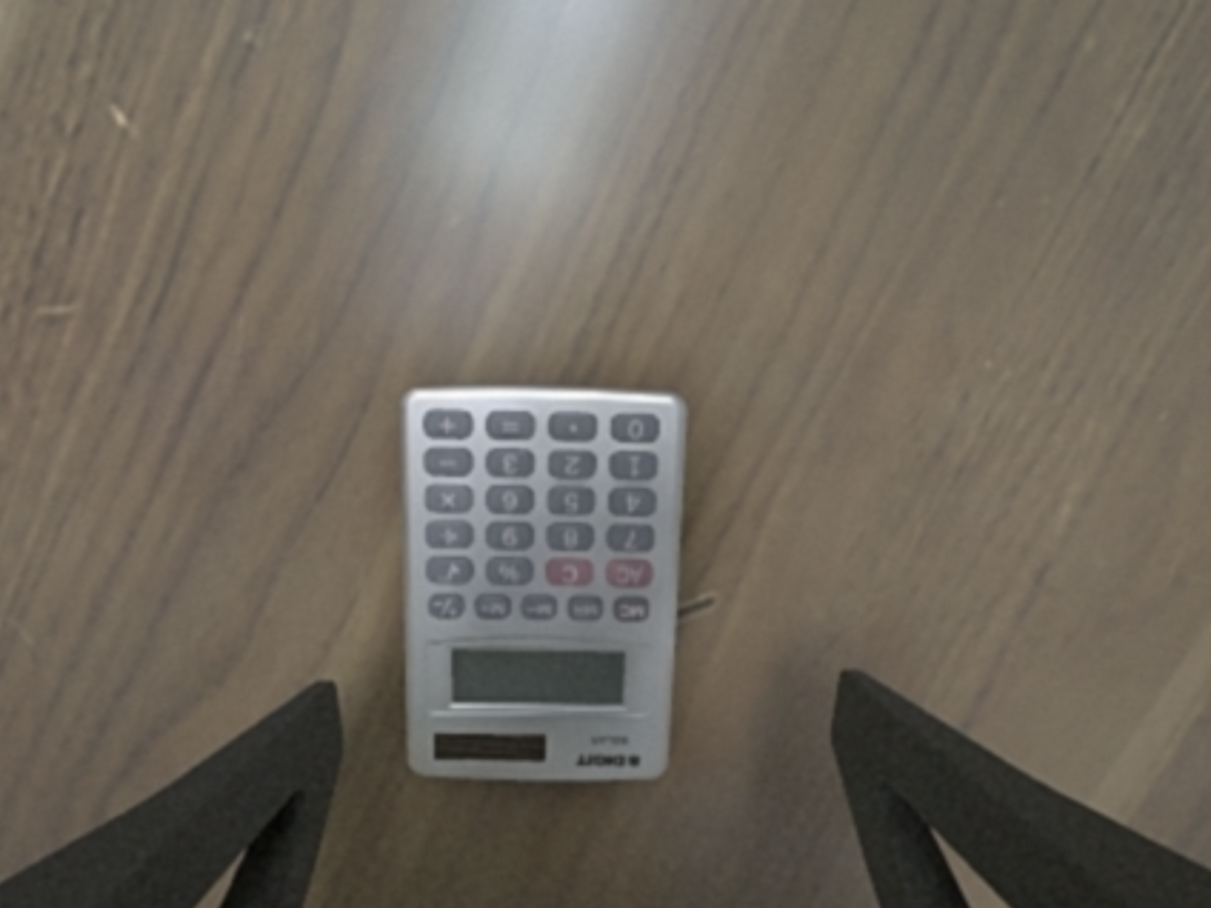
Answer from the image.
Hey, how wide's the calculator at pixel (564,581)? 5.6 cm
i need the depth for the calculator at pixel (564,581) 13.6 cm
